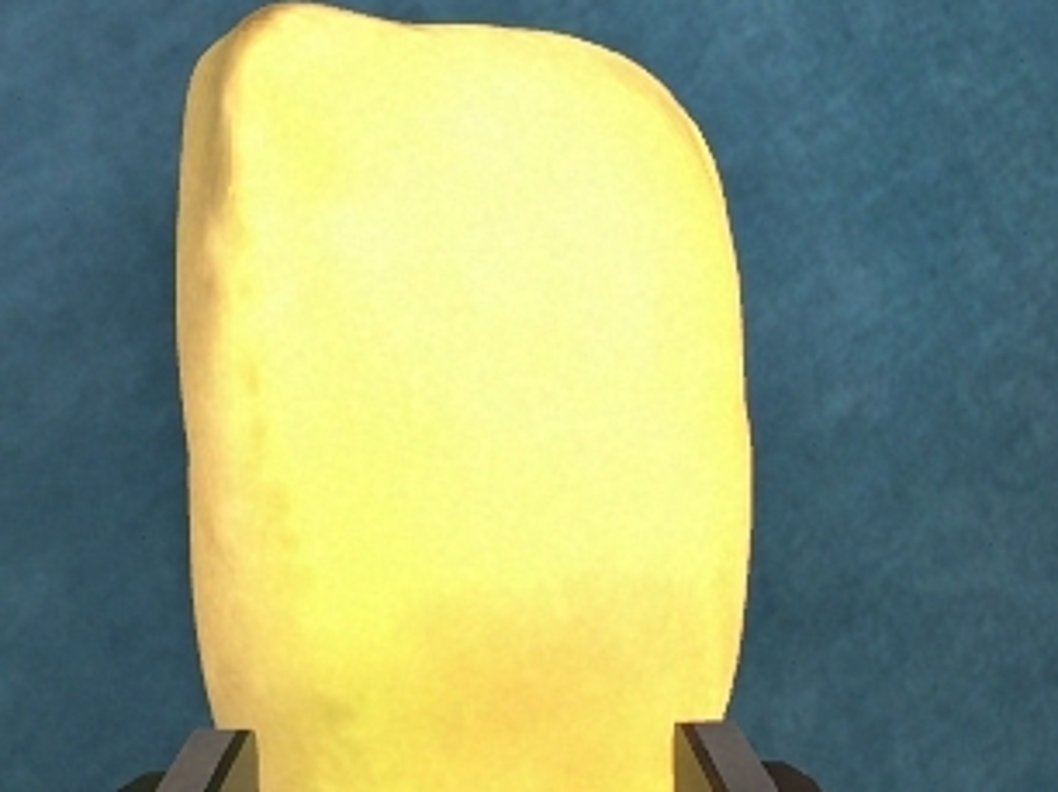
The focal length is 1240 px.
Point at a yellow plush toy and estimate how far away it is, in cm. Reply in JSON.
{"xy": [471, 745], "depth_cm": 18.9}
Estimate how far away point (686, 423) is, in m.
0.208
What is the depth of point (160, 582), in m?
0.277
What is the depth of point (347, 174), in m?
0.188
